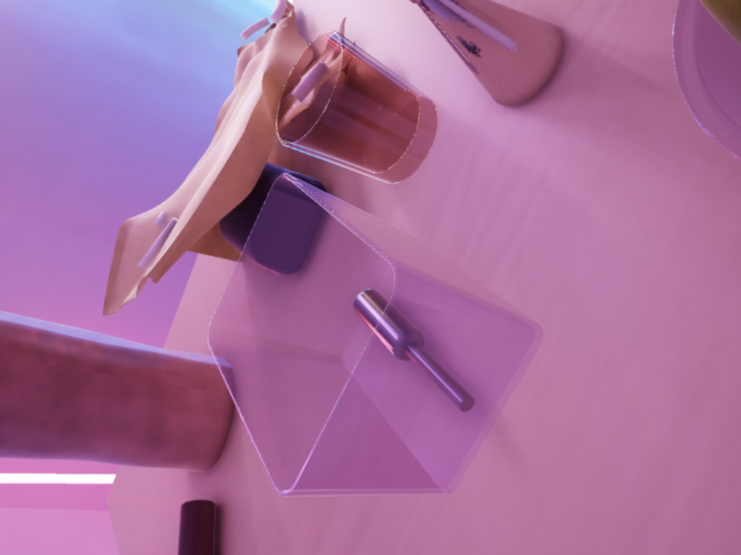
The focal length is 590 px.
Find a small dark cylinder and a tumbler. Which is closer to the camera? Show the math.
Small dark cylinder: at (203, 525), depth ≈ 41.9 cm
Tumbler: at (335, 101), depth ≈ 30.4 cm
Comparison: 30.4 < 41.9
Closer to the camera: tumbler
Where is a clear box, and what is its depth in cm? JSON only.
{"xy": [461, 337], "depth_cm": 22.3}
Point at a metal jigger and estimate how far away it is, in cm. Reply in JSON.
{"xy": [509, 70], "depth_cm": 28.4}
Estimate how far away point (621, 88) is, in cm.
25.3
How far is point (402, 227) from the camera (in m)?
0.35
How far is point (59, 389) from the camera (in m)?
0.39
